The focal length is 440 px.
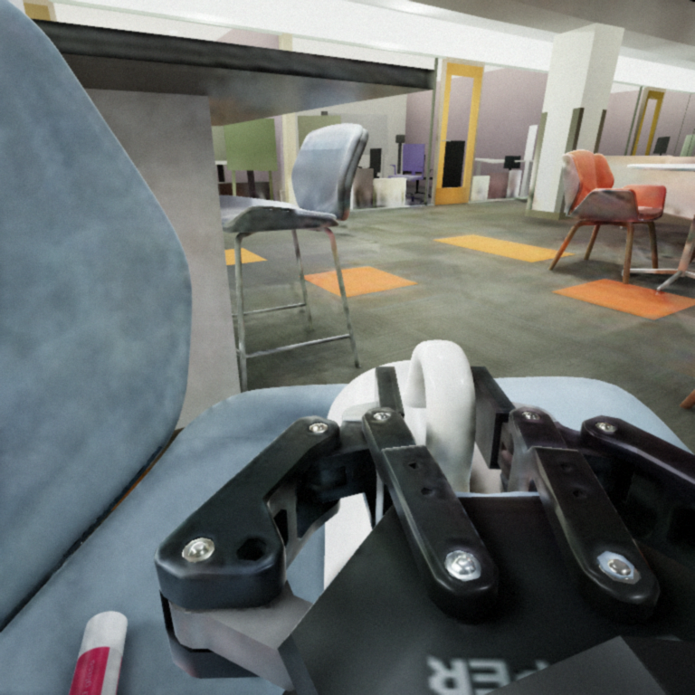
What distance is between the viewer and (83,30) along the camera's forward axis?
0.57 metres

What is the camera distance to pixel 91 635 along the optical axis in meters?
0.18

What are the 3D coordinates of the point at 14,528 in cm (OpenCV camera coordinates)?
(-16.8, 9.1, 22.0)

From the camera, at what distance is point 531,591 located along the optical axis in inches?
2.91

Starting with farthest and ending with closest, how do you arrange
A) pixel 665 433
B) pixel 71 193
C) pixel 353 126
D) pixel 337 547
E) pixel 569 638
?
pixel 353 126, pixel 665 433, pixel 71 193, pixel 337 547, pixel 569 638

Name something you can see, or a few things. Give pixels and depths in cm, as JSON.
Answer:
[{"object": "marker", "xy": [96, 677], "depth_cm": 17.0}, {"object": "stool", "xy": [346, 145], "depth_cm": 153.6}]

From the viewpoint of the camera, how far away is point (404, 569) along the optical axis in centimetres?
7.9

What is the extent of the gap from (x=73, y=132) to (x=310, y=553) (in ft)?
0.96

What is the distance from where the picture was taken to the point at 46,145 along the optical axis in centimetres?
26.1

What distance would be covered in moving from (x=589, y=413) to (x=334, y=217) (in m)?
1.36

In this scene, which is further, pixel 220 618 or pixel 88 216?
pixel 88 216

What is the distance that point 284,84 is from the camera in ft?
2.70

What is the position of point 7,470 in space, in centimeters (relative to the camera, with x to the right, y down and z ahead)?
(-17.1, 6.2, 21.9)

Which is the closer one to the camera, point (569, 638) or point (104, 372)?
point (569, 638)

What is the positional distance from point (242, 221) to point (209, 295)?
36.3 cm

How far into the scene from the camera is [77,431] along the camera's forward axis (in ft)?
0.85

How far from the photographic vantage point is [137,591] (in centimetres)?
21.8
